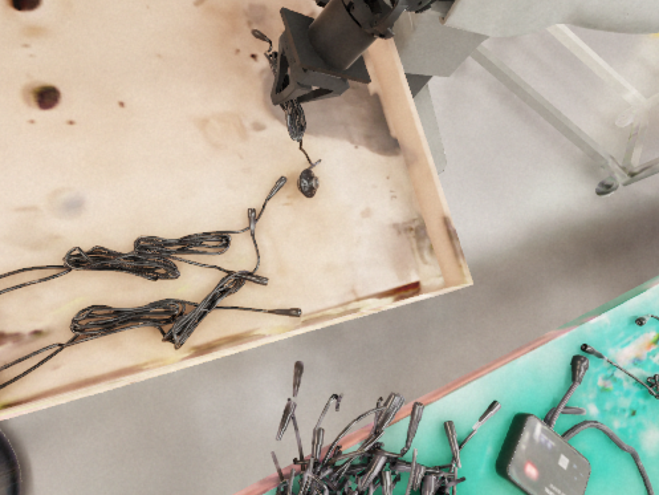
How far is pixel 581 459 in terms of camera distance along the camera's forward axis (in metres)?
0.447

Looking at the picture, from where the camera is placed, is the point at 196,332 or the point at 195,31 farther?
the point at 195,31

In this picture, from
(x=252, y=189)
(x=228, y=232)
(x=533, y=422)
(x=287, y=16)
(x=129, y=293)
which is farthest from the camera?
(x=252, y=189)

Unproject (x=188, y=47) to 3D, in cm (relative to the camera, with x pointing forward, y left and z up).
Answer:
(57.5, 19.4, 27.8)

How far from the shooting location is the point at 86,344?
1.475ft

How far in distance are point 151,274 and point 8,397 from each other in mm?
173

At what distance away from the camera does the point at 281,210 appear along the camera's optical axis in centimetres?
56.2

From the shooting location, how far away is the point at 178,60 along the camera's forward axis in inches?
22.24

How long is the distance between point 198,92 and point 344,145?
0.216m

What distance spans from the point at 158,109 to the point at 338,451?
461 millimetres

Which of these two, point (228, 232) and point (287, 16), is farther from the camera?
point (228, 232)

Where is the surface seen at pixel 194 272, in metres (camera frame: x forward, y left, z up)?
(0.505, 0.163, -0.030)

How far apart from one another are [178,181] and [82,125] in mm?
124

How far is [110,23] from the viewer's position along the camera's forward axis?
545 mm

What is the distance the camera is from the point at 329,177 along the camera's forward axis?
60.0 centimetres

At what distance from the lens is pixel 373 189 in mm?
621

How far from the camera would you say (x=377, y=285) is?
1.912 feet
